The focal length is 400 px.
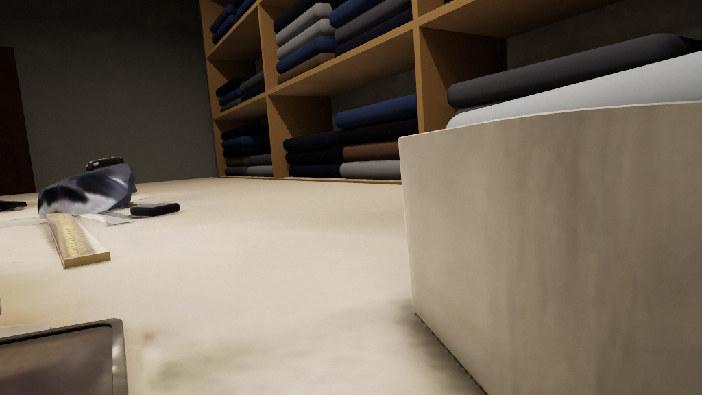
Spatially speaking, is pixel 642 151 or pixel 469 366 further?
pixel 469 366

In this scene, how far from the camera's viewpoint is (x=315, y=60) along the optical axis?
1535mm

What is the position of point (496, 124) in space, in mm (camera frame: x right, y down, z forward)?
(43, -21, 118)

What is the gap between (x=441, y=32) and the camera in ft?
3.458

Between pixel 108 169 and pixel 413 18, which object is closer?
pixel 108 169

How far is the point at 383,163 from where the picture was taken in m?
1.260

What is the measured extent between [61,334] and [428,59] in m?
0.992

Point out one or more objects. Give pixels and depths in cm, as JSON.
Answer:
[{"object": "long wooden ruler", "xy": [79, 249], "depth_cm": 42.7}, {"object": "flat black block", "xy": [145, 209], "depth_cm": 74.8}]

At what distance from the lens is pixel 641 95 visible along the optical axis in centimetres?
34.9

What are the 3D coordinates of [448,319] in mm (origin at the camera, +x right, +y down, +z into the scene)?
(42, 53, 173)

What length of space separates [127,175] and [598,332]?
41.62 inches

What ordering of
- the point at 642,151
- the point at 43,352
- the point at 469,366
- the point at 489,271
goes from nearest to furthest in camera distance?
1. the point at 642,151
2. the point at 489,271
3. the point at 469,366
4. the point at 43,352

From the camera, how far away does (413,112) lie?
1.127 m

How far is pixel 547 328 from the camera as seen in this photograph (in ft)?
0.368

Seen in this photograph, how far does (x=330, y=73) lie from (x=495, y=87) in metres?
0.775

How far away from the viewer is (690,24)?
834 millimetres

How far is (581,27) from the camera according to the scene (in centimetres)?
101.6

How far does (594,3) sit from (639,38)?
35.4 cm
